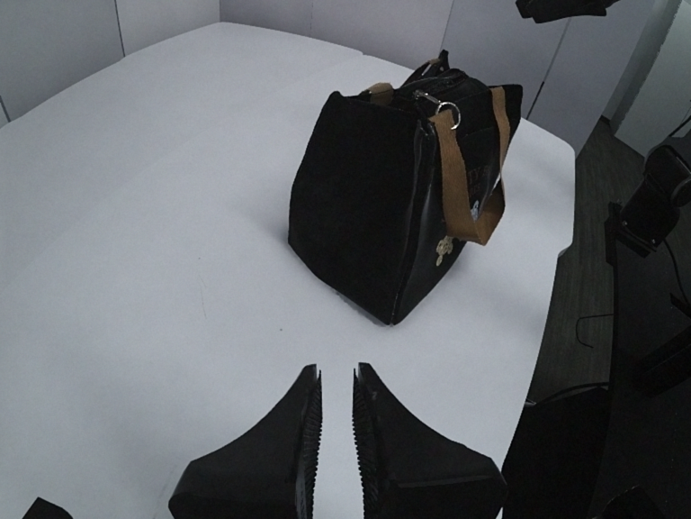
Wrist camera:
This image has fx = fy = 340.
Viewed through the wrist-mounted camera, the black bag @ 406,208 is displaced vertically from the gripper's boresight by 4.6 centimetres up.
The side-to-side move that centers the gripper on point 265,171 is 9.5 centimetres left.
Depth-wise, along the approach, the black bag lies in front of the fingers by 17.6 centimetres.
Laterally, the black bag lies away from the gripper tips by 6.0 centimetres right.
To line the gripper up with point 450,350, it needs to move 11.6 centimetres right.
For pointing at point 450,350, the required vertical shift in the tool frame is down.
